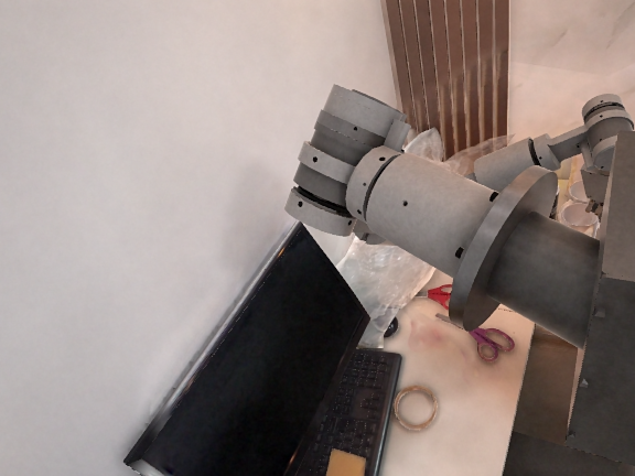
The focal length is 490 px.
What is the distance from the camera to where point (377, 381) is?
101.1 centimetres

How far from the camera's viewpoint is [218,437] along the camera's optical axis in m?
0.762

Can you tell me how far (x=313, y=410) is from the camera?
911mm

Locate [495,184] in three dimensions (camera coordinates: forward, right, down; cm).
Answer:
(78.3, 29.0, -8.7)

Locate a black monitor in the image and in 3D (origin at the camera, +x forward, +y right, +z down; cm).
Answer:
(262,375), at (83.4, -9.0, 22.9)

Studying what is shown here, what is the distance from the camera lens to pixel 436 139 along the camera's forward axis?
130.1 cm

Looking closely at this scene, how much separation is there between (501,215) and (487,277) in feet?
0.208

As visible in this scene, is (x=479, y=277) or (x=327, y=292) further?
(x=327, y=292)

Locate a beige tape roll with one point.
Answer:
[415, 428]

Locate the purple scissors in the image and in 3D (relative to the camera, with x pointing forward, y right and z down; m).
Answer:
(477, 334), at (1.036, 0.345, 0.208)

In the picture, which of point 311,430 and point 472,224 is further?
point 311,430

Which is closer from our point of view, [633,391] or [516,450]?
[633,391]

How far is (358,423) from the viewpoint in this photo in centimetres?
95.8

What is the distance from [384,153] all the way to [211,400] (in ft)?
1.563

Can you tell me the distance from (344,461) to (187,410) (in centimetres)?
23.8

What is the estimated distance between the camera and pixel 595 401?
1.286 ft

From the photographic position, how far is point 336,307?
0.980 m

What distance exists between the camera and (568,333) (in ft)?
1.278

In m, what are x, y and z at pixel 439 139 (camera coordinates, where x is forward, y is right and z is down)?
(1.298, 0.327, -0.264)
